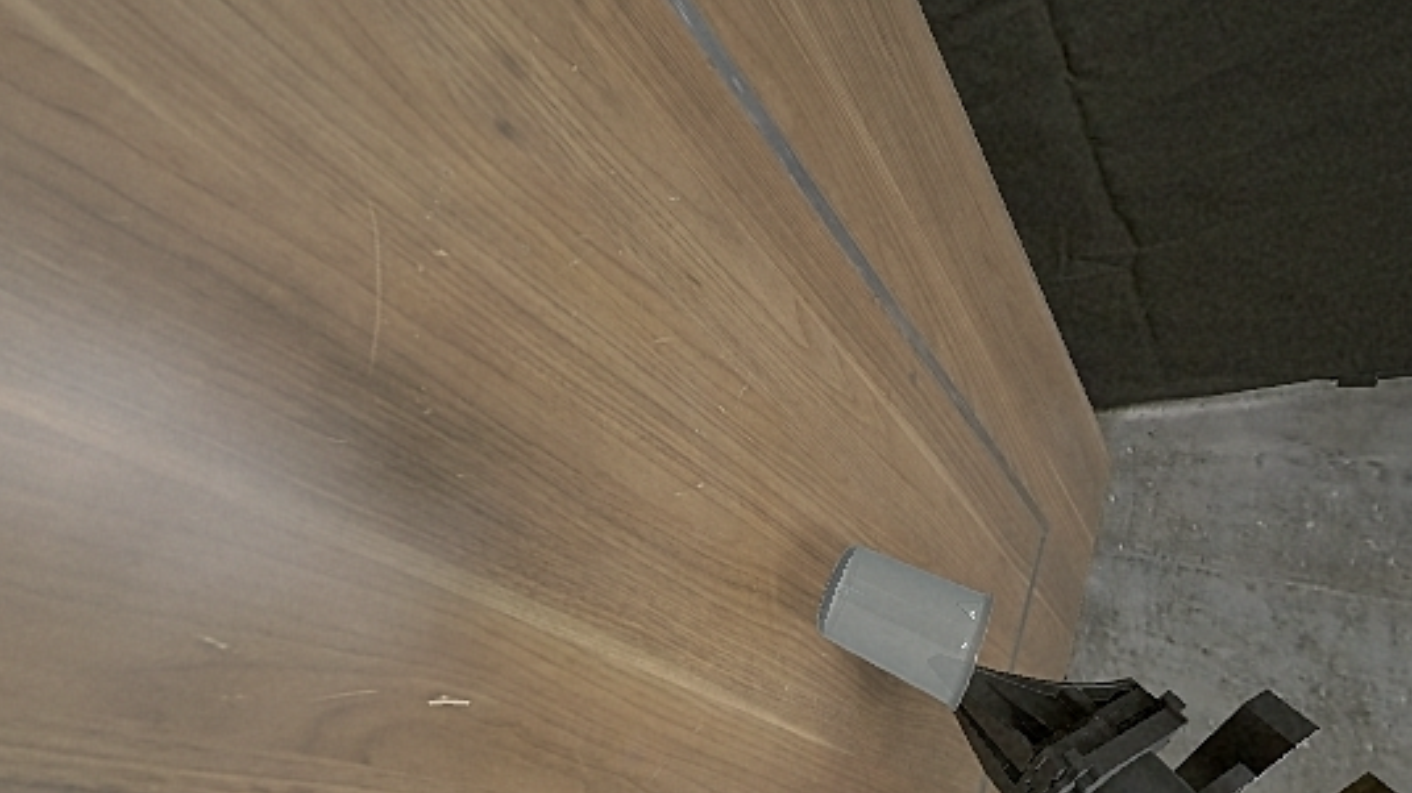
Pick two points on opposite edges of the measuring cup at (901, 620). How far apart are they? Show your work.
True size ≈ 6.7 cm
Opposite edges: (884, 668), (921, 569)
Size in the image = √((921 − 884)² + (668 − 569)²) = 106 px
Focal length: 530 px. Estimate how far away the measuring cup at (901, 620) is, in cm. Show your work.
Depth = focal length × true size ÷ size in the image = 530 × 6.7 ÷ 106 = 33.5 cm
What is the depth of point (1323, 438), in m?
0.819
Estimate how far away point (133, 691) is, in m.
0.189
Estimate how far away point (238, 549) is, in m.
0.205
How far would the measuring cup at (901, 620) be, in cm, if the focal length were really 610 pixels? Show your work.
Depth = focal length × true size ÷ size in the image = 610 × 6.7 ÷ 106 = 38.6 cm
